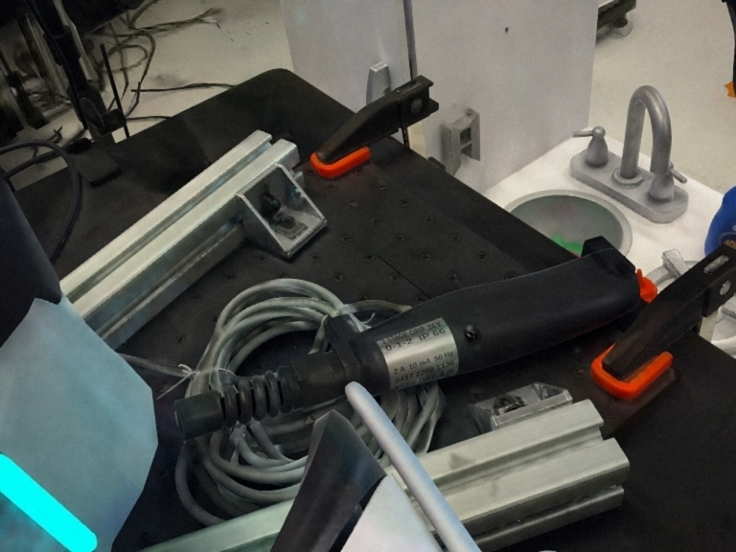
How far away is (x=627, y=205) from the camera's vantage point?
1002mm

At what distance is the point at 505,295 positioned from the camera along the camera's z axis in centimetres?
43.7

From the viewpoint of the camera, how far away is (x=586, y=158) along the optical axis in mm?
1048

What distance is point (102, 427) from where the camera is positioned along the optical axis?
33.9 centimetres

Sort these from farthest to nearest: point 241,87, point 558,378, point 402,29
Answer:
point 402,29, point 241,87, point 558,378

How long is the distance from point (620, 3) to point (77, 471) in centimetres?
206.1

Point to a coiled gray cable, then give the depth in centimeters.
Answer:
[226,353], 46.2 centimeters

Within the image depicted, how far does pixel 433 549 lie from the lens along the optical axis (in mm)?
242

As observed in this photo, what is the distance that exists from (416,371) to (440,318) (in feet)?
0.102

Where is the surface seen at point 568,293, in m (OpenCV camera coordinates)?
(0.108, 0.010, 0.441)

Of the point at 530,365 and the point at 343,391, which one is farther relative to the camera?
the point at 530,365

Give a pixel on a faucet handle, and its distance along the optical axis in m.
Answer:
[663, 185], 0.965 m

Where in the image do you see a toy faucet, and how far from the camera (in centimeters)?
(654, 108), 87.7 centimeters

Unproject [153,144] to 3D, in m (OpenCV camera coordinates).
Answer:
(-0.175, -0.107, 0.667)

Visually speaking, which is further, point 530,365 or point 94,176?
point 94,176

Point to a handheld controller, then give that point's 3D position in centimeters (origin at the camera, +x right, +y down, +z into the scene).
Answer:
(417,349), at (2.5, 3.7, 41.2)

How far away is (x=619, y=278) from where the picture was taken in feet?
1.479

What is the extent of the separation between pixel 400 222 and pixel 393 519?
326 mm

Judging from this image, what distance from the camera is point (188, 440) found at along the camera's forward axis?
1.256 ft

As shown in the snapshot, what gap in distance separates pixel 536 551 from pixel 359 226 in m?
0.246

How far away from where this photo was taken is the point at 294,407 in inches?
15.74
